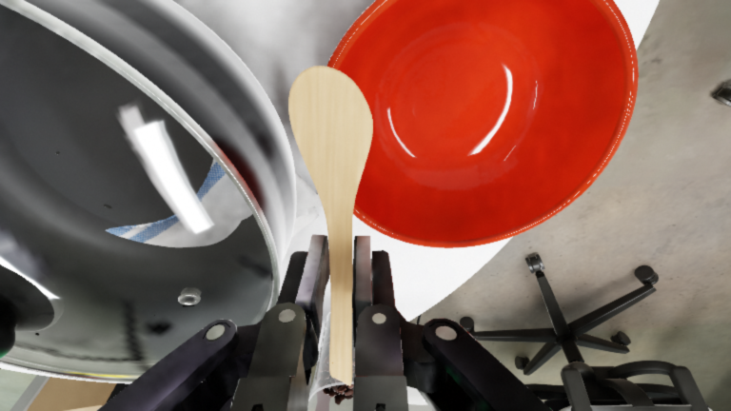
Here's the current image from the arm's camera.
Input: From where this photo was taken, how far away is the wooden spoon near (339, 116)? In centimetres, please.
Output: 12.5 cm
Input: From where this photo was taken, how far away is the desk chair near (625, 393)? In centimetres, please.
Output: 99.5 cm
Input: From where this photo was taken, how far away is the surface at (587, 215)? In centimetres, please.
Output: 117.7 cm
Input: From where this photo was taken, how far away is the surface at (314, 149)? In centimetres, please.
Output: 12.7 cm
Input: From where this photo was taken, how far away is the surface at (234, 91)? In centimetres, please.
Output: 16.9 cm
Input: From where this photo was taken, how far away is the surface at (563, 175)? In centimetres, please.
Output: 21.9 cm
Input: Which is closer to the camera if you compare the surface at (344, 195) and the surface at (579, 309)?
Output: the surface at (344, 195)
